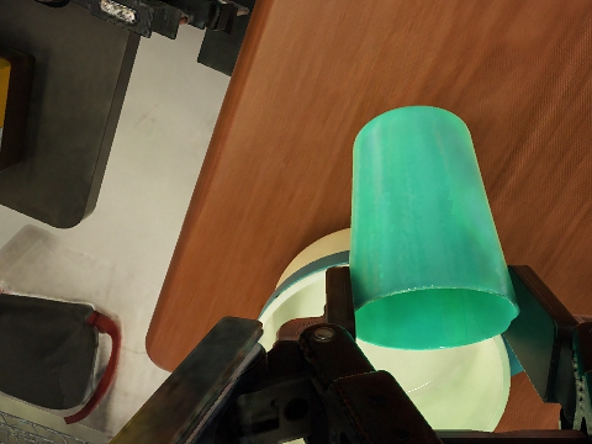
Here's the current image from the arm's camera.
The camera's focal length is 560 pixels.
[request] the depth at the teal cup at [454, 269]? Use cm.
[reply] The depth is 14.0 cm.
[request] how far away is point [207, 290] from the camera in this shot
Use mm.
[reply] Approximately 329 mm.
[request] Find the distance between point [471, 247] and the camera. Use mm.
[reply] Maybe 145 mm.
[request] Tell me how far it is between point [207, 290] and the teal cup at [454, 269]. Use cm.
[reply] ~21.2 cm
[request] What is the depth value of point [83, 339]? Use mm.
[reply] The camera is 1244 mm from point [83, 339].
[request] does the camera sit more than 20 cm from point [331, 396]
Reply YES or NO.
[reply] NO
